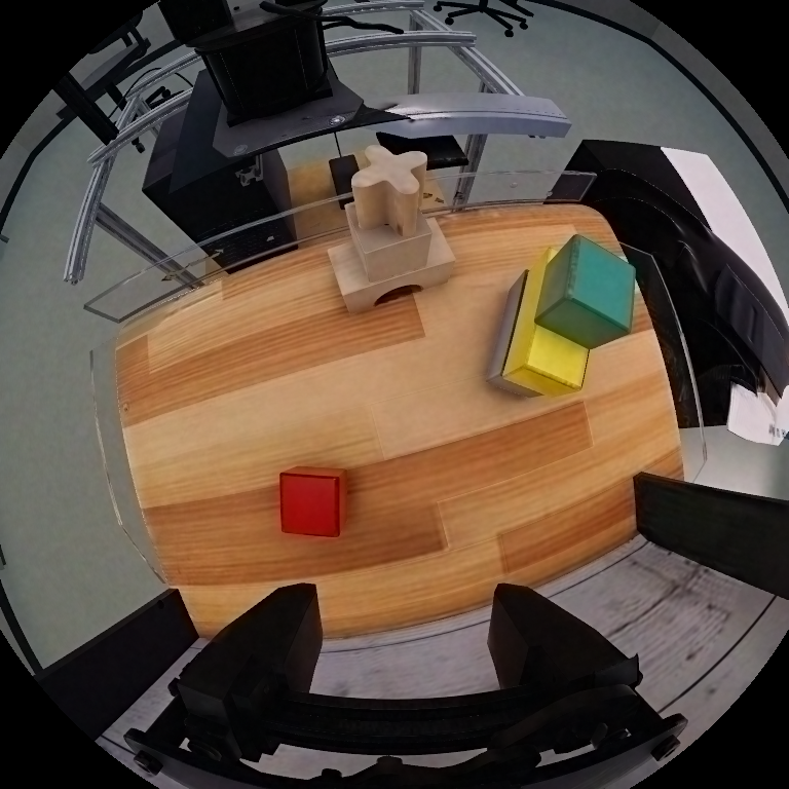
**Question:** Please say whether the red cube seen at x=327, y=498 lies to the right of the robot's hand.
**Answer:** No

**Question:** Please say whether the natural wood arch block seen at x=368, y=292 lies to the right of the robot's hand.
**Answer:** No

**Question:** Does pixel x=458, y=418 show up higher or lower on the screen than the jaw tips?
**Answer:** Higher

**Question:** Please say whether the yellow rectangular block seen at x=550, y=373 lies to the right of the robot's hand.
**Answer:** Yes

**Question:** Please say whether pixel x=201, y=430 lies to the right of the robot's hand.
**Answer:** No

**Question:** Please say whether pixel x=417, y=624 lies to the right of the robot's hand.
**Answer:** Yes

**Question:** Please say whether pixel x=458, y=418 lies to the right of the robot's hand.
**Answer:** Yes

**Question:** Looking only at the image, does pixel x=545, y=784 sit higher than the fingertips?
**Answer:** No

